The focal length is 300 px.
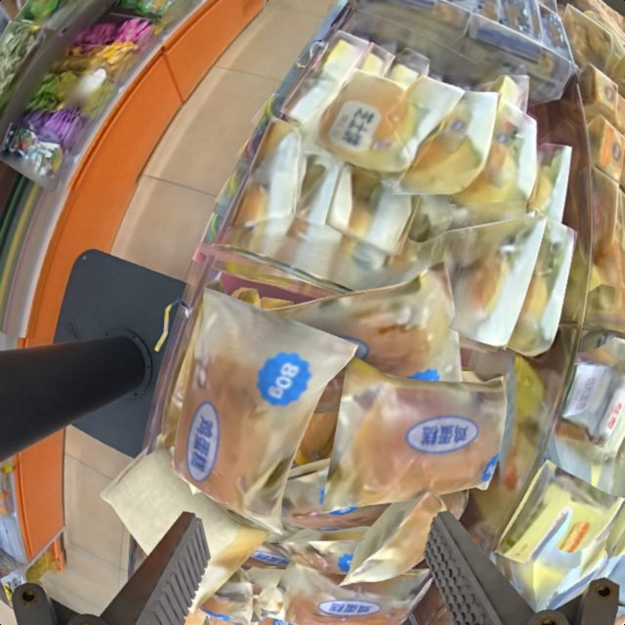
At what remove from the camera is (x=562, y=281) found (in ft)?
0.643

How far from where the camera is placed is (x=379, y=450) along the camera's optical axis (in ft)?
0.499

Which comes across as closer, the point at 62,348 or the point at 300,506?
the point at 300,506

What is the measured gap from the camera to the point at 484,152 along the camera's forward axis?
7.89 inches

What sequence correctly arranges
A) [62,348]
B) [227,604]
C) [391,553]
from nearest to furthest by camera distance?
[391,553] < [227,604] < [62,348]

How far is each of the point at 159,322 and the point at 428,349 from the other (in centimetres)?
70.9

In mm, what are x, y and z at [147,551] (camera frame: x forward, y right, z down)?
(163, -131, 189)

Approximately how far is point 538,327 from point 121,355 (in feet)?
2.393

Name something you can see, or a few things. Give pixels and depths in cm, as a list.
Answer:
- yellow snack packet [561, 485]: 13.2 cm
- clear cake packet [422, 427]: 15.4 cm

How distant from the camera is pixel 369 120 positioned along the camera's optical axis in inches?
7.85

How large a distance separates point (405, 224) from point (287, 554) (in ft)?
1.013

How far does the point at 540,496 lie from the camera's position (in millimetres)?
138

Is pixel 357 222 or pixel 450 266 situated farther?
pixel 357 222

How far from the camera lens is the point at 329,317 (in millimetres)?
179

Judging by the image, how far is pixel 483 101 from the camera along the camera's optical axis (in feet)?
0.622

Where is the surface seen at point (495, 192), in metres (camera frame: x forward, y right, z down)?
(0.209, 0.154, -0.100)

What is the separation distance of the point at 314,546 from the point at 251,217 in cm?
27.6

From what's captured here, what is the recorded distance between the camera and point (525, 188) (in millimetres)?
205
